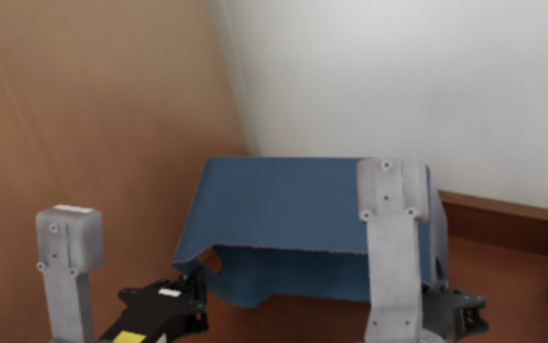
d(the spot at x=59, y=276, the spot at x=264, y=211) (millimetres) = 197
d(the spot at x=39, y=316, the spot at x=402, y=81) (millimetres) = 443
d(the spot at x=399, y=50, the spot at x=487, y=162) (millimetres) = 155
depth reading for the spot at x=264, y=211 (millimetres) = 651
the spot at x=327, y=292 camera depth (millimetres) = 773
